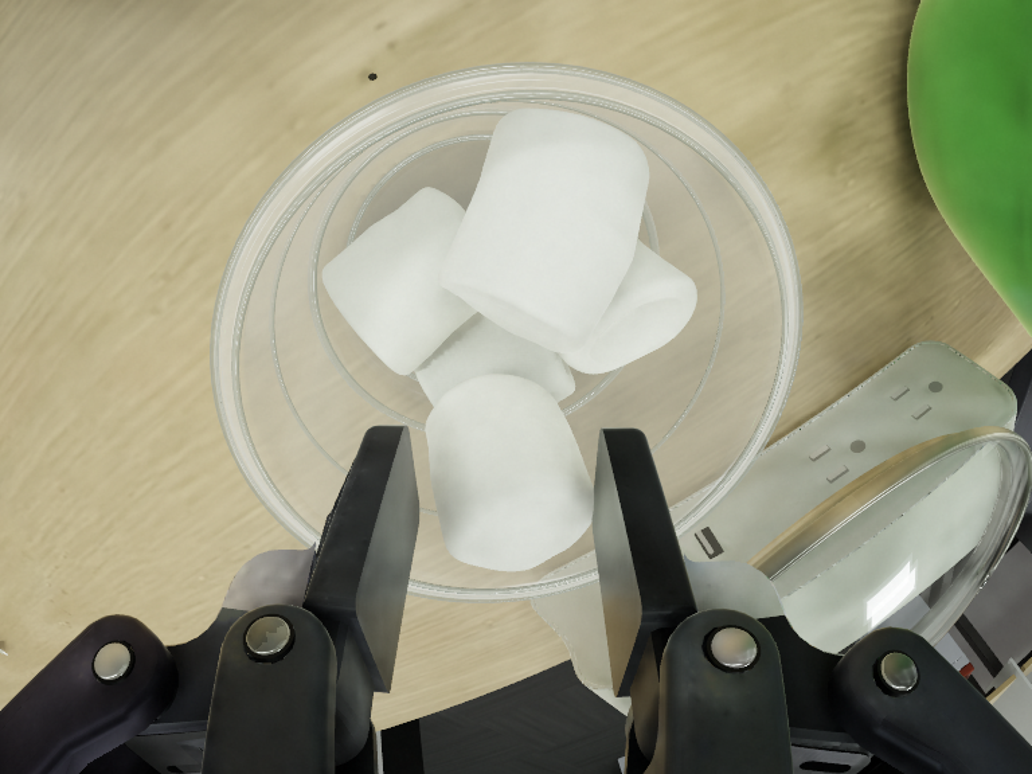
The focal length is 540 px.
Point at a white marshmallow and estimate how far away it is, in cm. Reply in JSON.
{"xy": [518, 255], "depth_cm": 7.0}
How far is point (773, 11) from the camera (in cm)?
10.4
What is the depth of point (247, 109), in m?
0.099
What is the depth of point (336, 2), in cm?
9.1
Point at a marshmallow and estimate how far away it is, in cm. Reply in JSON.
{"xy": [522, 462], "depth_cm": 8.7}
